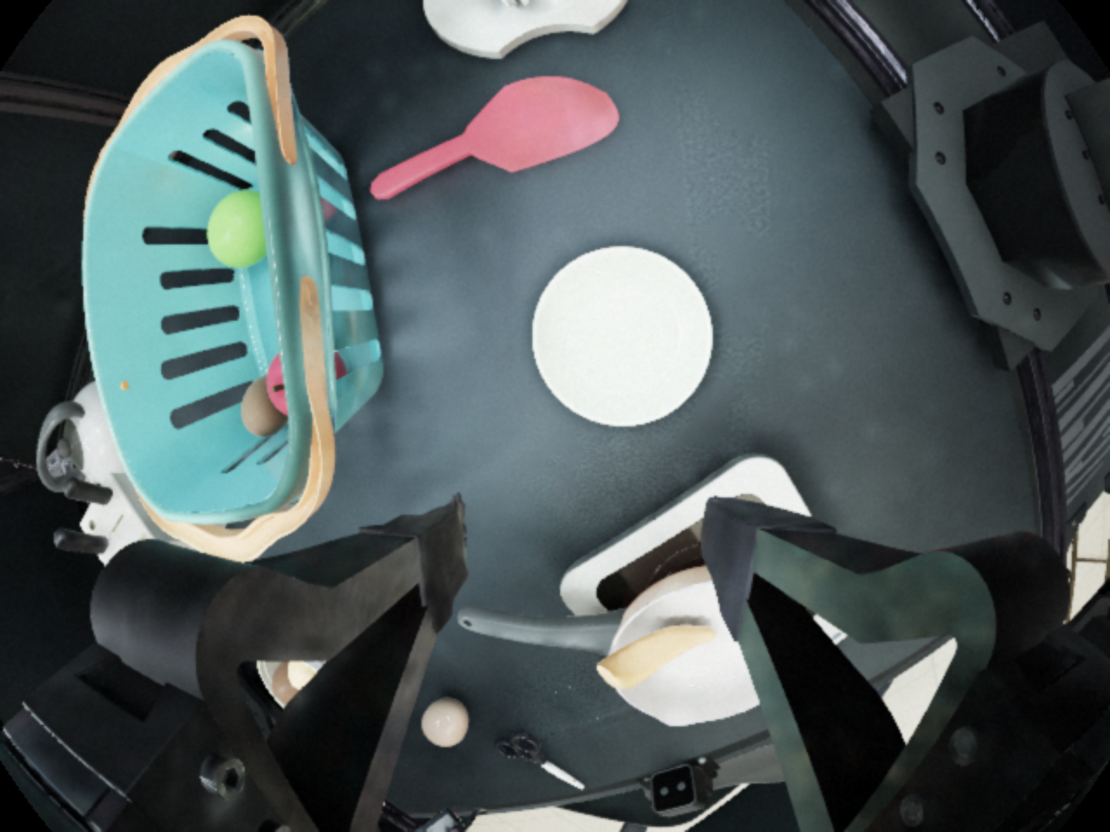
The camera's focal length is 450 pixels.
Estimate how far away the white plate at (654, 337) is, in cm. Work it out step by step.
True size: about 9.8 cm
Edge pixels: (558, 400), (685, 273)
Size in the image = sqrt((685 - 558)^2 + (400 - 273)^2) = 180 px
Distance = focal length * true size / size in the image = 450 * 9.8 / 180 = 24.5 cm
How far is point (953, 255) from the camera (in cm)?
17.2
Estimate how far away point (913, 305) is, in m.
0.213
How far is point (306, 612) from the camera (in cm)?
4.1
